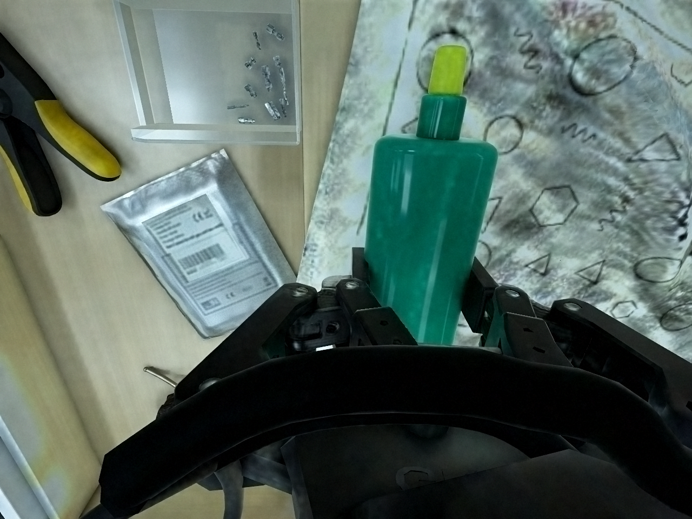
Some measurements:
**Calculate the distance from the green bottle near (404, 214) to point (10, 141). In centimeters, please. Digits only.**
35.9

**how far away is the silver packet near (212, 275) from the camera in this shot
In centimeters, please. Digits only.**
36.9

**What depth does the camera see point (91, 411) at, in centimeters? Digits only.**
46.9

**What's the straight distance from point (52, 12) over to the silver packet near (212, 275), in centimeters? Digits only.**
25.4

